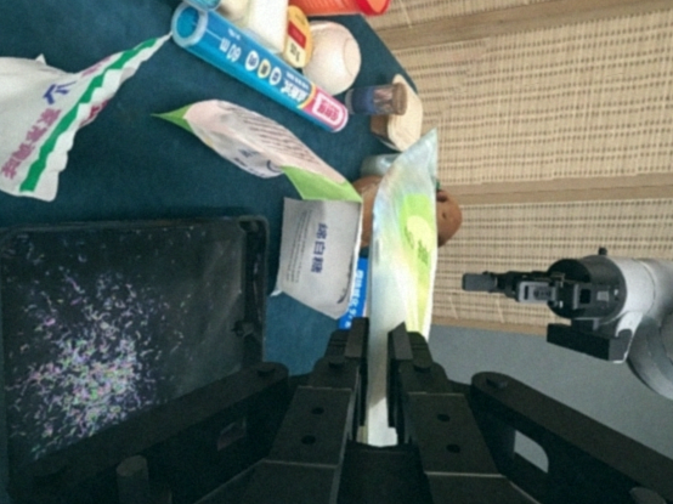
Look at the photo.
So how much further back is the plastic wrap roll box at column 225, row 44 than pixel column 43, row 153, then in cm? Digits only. 21.4
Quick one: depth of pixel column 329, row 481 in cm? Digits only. 6.1
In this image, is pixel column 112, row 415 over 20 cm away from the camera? yes
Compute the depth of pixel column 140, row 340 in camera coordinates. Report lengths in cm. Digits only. 39.9
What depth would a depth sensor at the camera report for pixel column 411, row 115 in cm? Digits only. 83.8
